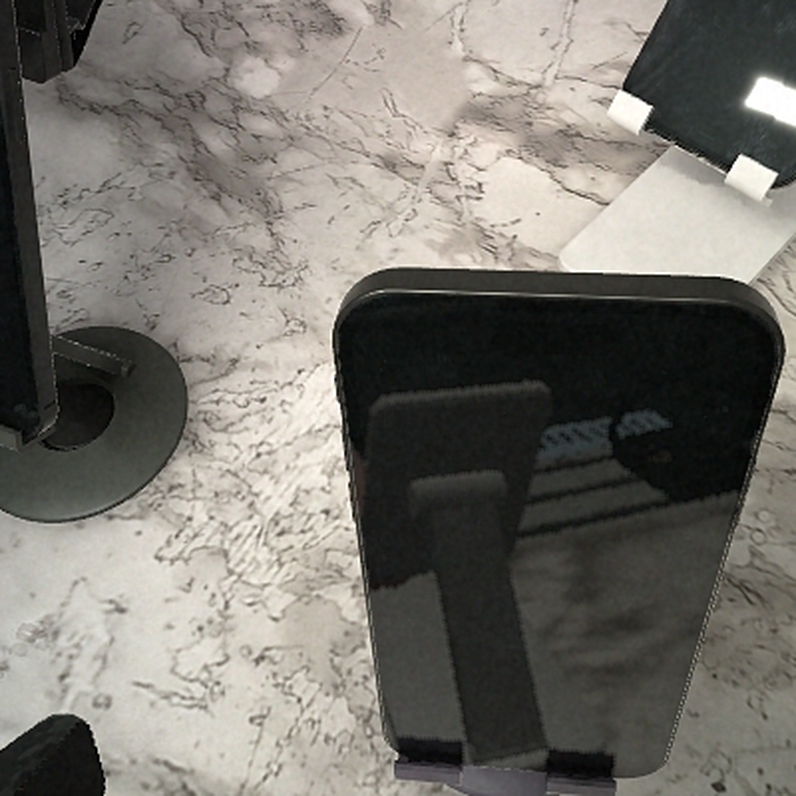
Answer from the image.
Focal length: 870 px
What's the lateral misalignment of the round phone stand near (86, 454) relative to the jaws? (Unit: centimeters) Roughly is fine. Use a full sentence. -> The sideways correction needed to align the end effector with the round phone stand near (86, 454) is 15 centimeters to the left.
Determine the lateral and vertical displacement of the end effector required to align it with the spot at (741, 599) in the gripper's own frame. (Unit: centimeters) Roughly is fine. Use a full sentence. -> Move the gripper 8 centimeters to the right and 11 centimeters down.
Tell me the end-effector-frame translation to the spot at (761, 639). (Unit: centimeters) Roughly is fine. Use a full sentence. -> It's 9 centimeters to the right, 12 centimeters down and 15 centimeters forward in the gripper's frame.
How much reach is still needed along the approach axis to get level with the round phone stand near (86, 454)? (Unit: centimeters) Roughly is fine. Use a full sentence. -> Measured along the approach axis, the fingertips are short of the round phone stand near (86, 454) by 19 centimeters.
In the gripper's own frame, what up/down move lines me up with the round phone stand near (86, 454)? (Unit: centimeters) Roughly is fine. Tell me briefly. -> Move 9 centimeters down.
